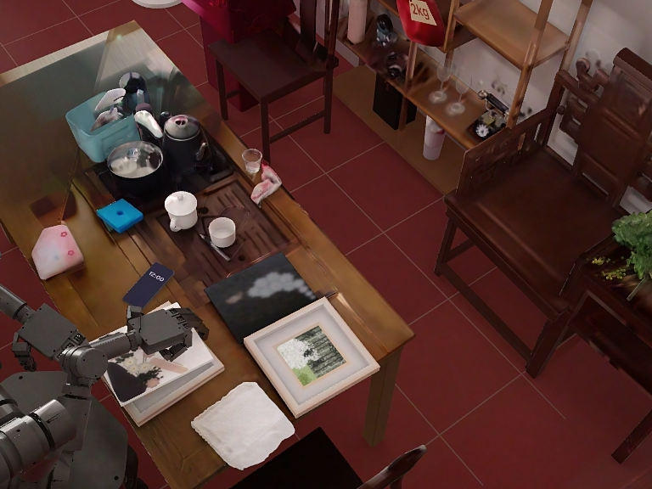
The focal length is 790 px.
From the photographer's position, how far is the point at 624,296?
2266 mm

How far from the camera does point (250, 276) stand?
2.214 meters

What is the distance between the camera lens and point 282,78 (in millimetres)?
3181

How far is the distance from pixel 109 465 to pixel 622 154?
184.8cm

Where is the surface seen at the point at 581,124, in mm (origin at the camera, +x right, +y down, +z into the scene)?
(857, -403, 2649)

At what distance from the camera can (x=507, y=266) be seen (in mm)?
2606

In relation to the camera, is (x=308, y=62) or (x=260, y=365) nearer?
(x=260, y=365)

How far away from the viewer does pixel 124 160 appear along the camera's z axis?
2396 mm

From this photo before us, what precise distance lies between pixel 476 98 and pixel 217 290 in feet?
4.930

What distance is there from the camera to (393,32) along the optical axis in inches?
128.75

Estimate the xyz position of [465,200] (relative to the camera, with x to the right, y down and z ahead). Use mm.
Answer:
(484, -151, 2733)

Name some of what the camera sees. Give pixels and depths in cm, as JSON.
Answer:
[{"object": "armchair", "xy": [550, 214], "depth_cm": 270.0}, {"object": "black kettle", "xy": [193, 160], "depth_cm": 245.8}, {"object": "white cloth", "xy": [237, 418], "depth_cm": 196.6}, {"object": "chair", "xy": [282, 65], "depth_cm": 322.8}, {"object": "wine glass", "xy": [446, 66], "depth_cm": 307.0}]

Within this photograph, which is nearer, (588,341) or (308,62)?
(588,341)

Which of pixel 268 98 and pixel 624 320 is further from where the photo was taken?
pixel 268 98

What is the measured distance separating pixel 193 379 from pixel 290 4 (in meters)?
1.905

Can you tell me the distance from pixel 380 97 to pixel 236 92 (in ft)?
2.132

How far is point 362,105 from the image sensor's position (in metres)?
3.576

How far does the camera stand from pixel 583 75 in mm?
2548
